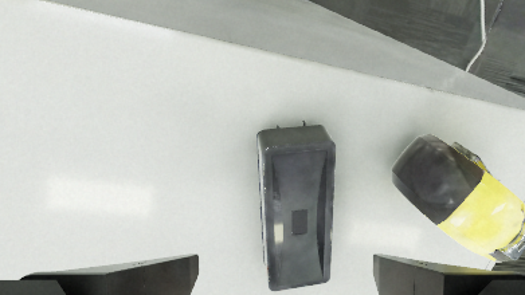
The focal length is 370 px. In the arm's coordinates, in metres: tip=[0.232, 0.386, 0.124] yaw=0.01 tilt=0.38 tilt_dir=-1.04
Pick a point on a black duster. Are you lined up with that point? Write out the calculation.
Black duster: at (298, 247)
Spot straight below the gripper: (270, 188)
Gap right in the picture ≈ 0.018 m
Gap up in the picture ≈ -0.052 m
Picture right, in the arm's axes = (cos(yaw), sin(yaw)) = (cos(0.01), sin(0.01)) = (1.000, 0.010)
Picture up, in the arm's axes = (-sin(yaw), cos(yaw)) = (-0.010, 1.000)
Move = gap right × picture right + gap up × picture up = 0.018 × (1.000, 0.010) + (-0.052) × (-0.010, 1.000) = (0.019, -0.052) m
New position = tip + move = (0.232, 0.386) + (0.019, -0.052) = (0.251, 0.334) m
Distance to move = √(0.019² + (-0.052)²) = 0.055 m
Lined up (within 0.02 m)? 0.055 ≥ 0.02, so no
